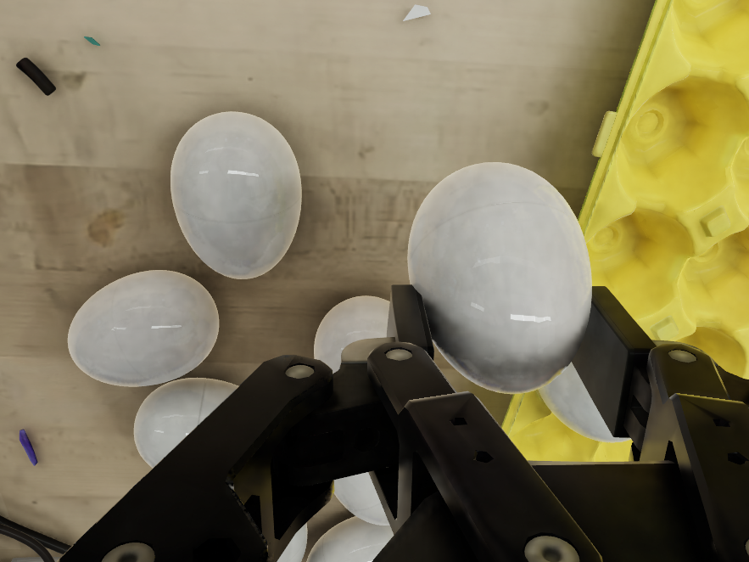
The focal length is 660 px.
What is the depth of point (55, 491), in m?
0.35
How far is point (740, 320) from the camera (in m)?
0.27
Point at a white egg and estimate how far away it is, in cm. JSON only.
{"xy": [528, 291], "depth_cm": 14.3}
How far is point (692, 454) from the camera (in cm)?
9.2
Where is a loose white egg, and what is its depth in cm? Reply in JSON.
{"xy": [227, 154], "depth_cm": 21.2}
